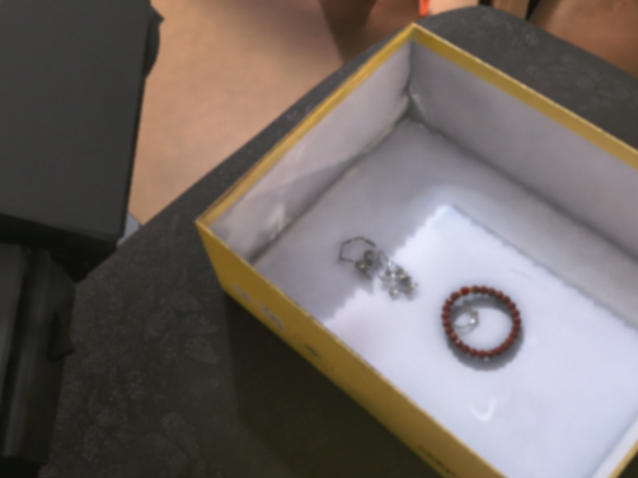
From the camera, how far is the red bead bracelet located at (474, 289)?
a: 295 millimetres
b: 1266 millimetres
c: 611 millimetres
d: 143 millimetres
c
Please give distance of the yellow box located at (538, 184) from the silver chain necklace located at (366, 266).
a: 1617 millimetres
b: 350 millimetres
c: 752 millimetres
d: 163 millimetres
d
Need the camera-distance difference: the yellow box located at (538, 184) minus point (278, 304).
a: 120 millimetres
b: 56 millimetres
a
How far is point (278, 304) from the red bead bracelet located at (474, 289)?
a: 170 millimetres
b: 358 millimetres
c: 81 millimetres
a
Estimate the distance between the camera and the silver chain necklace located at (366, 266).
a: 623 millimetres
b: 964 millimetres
a
